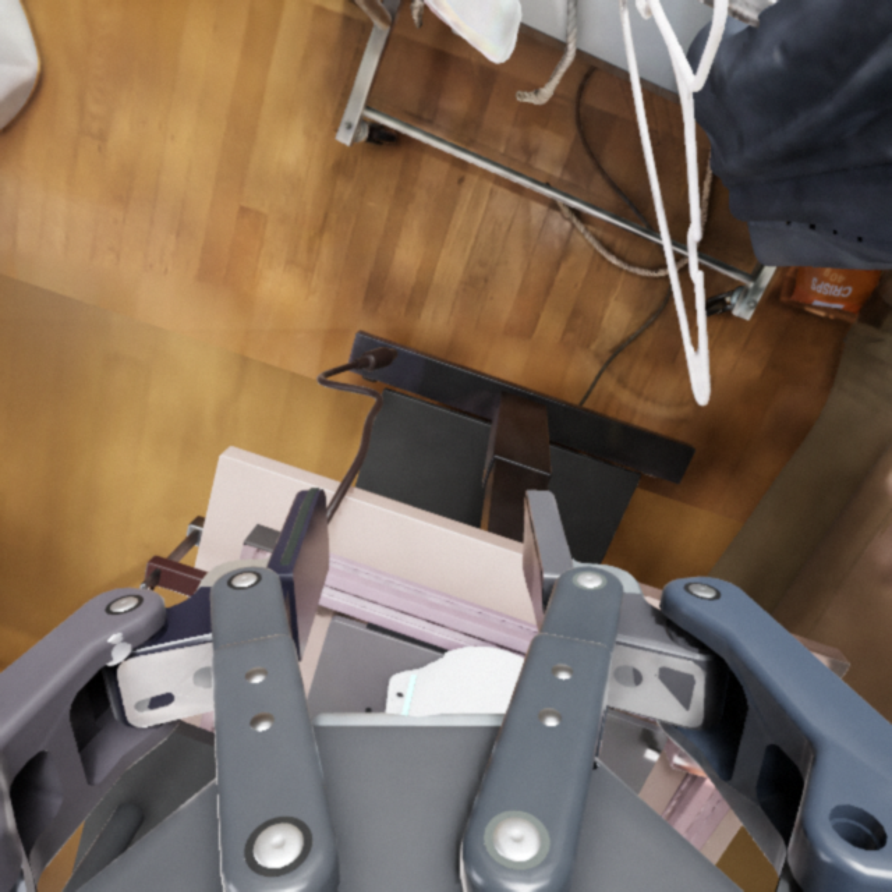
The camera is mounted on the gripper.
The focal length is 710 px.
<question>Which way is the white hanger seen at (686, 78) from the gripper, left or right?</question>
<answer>right</answer>
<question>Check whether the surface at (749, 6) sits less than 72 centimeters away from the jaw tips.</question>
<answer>Yes</answer>
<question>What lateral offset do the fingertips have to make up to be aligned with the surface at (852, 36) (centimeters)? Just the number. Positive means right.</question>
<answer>+18.6</answer>
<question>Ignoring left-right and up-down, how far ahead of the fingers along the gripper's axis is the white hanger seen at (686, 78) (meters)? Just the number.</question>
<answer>0.365</answer>
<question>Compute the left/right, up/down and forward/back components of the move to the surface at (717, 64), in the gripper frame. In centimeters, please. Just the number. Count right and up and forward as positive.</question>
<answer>(+18.6, +13.2, +38.6)</answer>
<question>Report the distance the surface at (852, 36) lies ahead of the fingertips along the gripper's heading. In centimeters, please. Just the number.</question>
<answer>21.2</answer>
